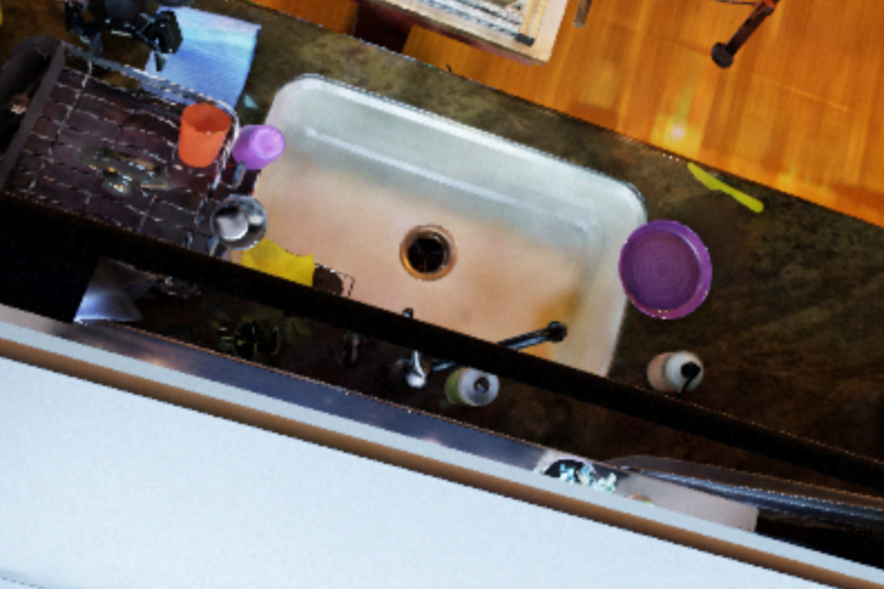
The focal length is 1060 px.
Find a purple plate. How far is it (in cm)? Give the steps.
Position in the image: (670, 273)
Edges: (665, 220), (665, 318)
Apparent size = 318 - 220 = 98 px
Physical size ≈ 18.2 cm
Distance = focal length × physical size / apparent size = 1060 × 18.2 / 98 = 196.9 cm
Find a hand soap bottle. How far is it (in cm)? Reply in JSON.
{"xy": [666, 369], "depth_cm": 181.7}
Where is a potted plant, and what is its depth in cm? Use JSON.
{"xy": [255, 340], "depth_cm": 170.6}
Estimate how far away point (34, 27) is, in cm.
178.3
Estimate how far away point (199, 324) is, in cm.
174.2
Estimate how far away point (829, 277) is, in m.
2.060
